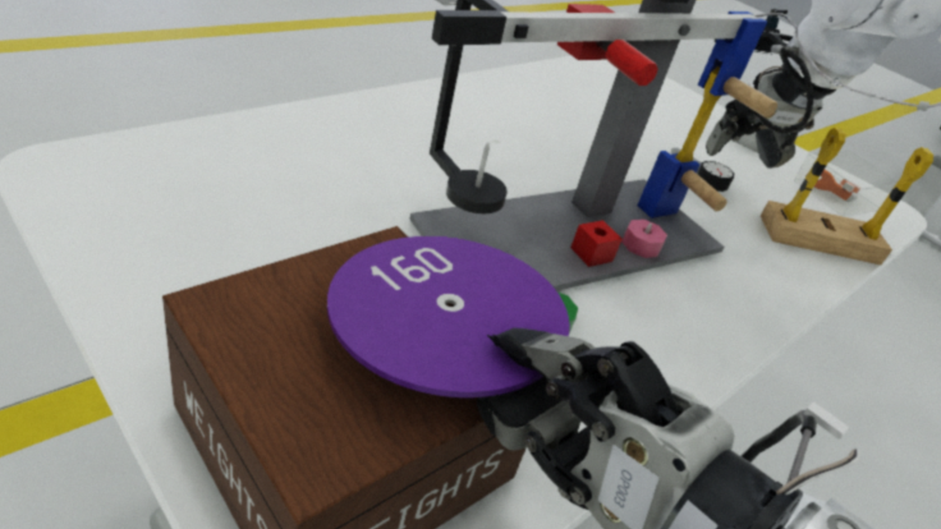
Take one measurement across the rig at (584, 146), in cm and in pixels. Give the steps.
Physical size ≈ 25.8 cm
Edges: (567, 288), (602, 5)
Apparent size = sqrt((602 - 567)^2 + (288 - 5)^2) = 285 px
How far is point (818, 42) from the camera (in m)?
0.656
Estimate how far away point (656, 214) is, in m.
0.756
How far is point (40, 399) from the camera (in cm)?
118.8
